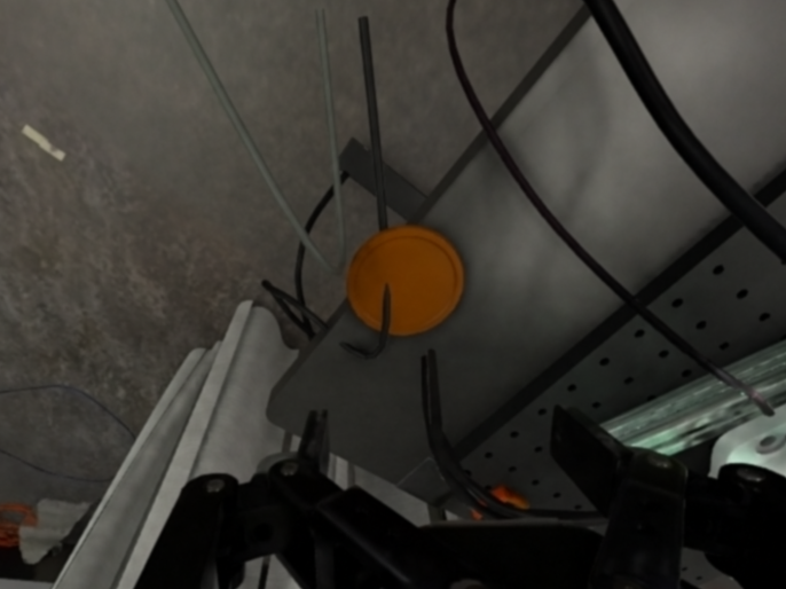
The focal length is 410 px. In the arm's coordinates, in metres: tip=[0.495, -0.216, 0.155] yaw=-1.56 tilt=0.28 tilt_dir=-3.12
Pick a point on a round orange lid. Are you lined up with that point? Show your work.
Round orange lid: at (415, 281)
Going straight down, the gripper lands at: (405, 313)
Gap right in the image ≈ 0.005 m
Gap up in the image ≈ 0.021 m
Image right, in the arm's axes = (cos(yaw), sin(yaw)) = (cos(-1.56), sin(-1.56)) = (0.011, -1.000)
Image up, in the arm's axes = (-sin(yaw), cos(yaw)) = (1.000, 0.011)
Move = gap right × image right + gap up × image up = 0.005 × (0.011, -1.000) + 0.021 × (1.000, 0.011) = (0.021, -0.005) m
New position = tip + move = (0.495, -0.216) + (0.021, -0.005) = (0.516, -0.221) m
Length of the move = √(0.021² + (-0.005)²) = 0.022 m
Lined up (within 0.02 m)? 0.022 ≥ 0.02, so no
